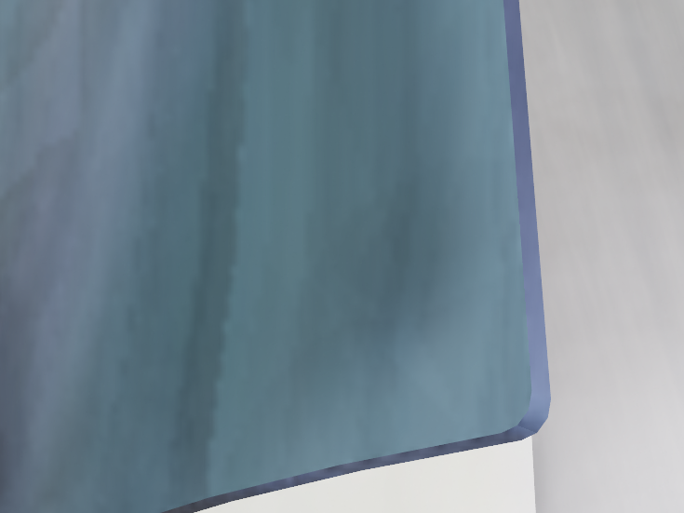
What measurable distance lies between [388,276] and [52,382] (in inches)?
1.55

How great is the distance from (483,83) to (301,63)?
0.038ft

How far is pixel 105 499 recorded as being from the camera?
60 millimetres

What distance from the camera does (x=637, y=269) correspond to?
0.31 m

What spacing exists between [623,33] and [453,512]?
0.16 meters

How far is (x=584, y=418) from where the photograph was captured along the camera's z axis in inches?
11.16

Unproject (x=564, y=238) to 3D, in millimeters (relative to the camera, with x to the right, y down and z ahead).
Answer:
(55, -4, 298)

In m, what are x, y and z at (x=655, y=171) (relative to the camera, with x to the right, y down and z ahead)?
(0.085, -0.023, 0.329)

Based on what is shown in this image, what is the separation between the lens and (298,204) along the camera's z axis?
50mm

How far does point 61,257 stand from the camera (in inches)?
3.31

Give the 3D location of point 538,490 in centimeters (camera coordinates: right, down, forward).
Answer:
(4.3, 5.2, 26.8)

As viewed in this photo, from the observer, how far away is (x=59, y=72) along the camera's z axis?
10.2cm

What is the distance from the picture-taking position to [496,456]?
0.25m

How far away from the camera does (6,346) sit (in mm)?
98

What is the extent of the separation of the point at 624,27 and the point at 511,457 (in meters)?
0.14

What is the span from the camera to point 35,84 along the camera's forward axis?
11.3cm
